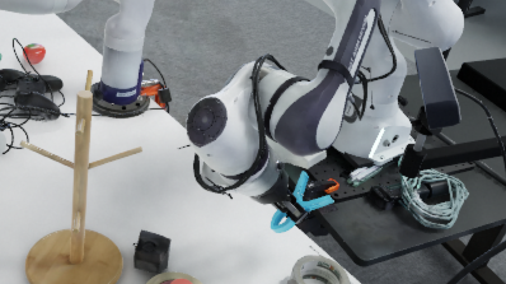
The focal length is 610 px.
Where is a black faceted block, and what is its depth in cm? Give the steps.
Pixel: (145, 251)
Edges: (147, 271), (155, 233)
Size in the image = √((155 - 147)² + (271 - 233)²) = 39 px
Actual size ≈ 6.7 cm
Depth = focal length · actual size / size in the image = 610 · 6.7 / 39 = 104.8 cm
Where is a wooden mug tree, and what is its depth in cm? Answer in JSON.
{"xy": [69, 265], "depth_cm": 103.8}
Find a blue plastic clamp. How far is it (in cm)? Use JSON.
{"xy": [303, 185], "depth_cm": 113.1}
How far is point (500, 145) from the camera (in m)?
0.761
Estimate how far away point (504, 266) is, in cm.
237.7
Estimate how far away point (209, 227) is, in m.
1.197
